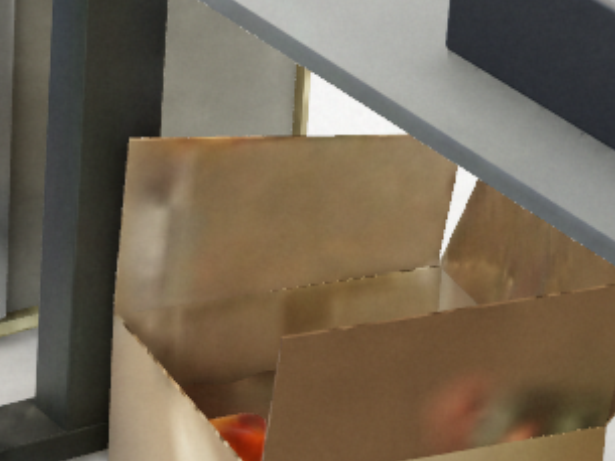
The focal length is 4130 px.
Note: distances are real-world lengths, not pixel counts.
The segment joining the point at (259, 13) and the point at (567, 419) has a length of 77 centimetres.
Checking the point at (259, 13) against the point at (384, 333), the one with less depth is the point at (259, 13).
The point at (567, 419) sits 325 centimetres from the camera.
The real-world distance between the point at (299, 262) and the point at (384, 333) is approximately 34 centimetres.
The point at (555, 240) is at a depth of 339 centimetres.
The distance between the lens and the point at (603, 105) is 242 centimetres.
